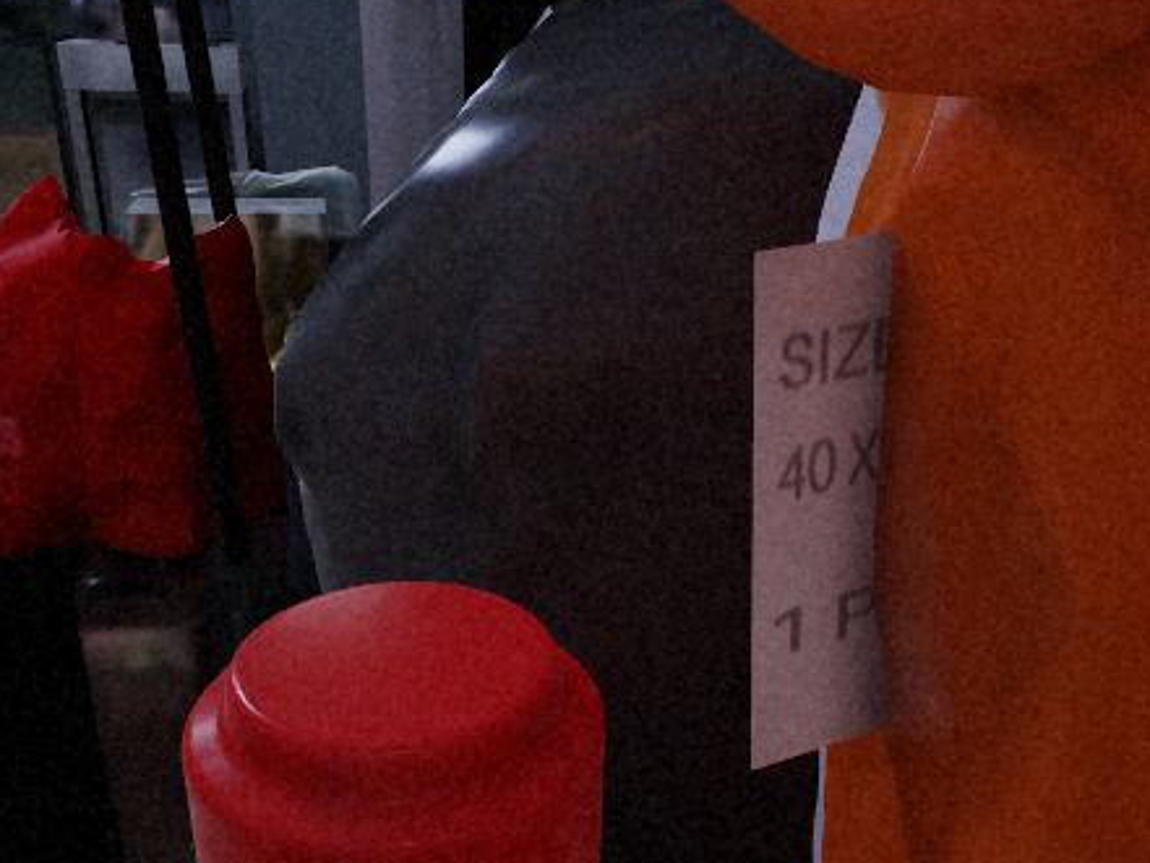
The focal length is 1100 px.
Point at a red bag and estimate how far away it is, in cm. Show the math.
Position in the image: (82, 345)
Endpoints: (30, 188), (36, 554)
Apparent size = √((36 − 30)² + (554 − 188)²) = 366 px
True size ≈ 23.7 cm
Depth = focal length × true size / apparent size = 1100 × 23.7 / 366 = 71.2 cm
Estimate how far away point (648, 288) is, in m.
0.22
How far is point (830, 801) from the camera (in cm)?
14.5
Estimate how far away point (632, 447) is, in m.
0.23
